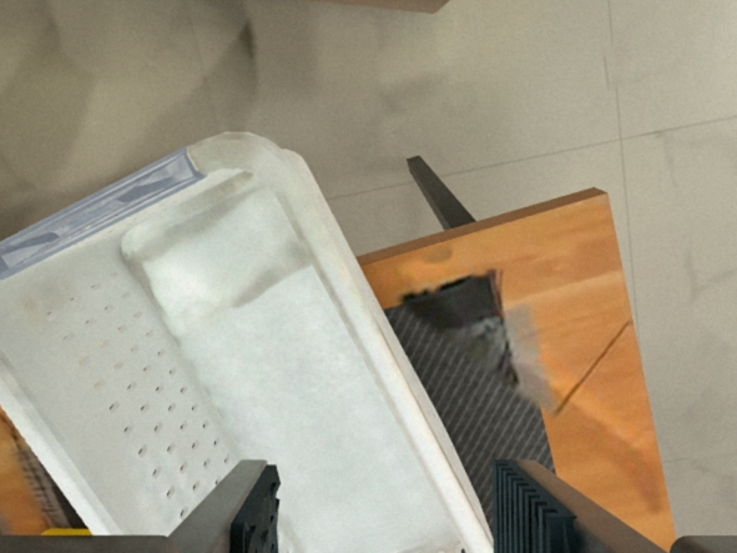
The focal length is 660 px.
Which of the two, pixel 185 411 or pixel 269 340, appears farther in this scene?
pixel 269 340

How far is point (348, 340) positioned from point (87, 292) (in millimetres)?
132

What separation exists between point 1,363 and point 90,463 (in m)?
0.051

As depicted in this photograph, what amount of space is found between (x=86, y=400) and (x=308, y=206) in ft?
0.423

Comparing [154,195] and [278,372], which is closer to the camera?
[154,195]

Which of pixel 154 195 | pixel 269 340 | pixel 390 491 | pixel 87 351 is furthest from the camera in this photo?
pixel 390 491

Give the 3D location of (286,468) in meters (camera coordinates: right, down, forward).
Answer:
(-0.047, 0.110, 0.372)

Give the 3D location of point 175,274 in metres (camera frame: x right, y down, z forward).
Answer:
(-0.101, -0.001, 0.339)

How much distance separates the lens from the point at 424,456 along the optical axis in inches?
9.17

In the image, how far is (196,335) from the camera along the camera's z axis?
0.348 metres

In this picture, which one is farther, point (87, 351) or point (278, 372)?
point (278, 372)

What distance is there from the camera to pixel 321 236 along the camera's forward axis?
0.689ft

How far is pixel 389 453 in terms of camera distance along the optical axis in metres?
0.370

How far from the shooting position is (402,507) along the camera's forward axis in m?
0.380

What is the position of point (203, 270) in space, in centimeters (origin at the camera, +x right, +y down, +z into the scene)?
(-8.6, -0.3, 33.8)

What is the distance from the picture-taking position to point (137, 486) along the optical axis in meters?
0.267

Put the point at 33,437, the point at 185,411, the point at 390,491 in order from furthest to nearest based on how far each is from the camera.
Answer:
the point at 390,491
the point at 185,411
the point at 33,437

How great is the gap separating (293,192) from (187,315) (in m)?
0.164

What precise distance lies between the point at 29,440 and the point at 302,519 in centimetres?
19.2

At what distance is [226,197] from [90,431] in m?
0.130

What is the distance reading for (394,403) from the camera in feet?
0.745

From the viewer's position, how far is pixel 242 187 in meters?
0.327

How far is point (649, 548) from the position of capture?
0.275 ft
